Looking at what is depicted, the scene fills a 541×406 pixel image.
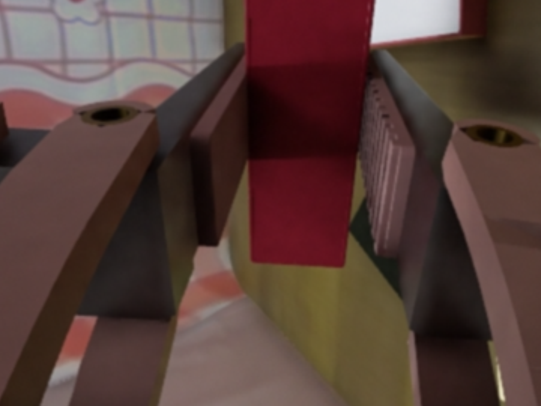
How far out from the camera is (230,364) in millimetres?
433

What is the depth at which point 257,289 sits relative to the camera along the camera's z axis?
48.2 cm

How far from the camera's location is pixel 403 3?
0.735 feet

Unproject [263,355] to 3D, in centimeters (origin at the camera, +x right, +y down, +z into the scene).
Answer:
(-0.4, 14.7, 43.6)

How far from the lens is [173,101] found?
0.067 m

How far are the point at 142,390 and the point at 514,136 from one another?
0.050m

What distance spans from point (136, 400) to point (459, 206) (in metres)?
0.040

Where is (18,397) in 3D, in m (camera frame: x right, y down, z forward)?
(-0.012, 0.009, 0.022)

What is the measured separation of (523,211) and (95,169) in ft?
0.118

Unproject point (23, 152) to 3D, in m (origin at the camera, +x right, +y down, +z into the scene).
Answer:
(-0.028, -0.006, 0.050)

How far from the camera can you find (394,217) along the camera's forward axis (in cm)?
6.1

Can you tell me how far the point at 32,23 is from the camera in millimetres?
332

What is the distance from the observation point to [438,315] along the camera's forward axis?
5.3cm

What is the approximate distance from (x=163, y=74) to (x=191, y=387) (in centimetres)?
29.7

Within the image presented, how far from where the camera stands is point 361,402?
0.353 metres

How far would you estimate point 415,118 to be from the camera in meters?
0.062
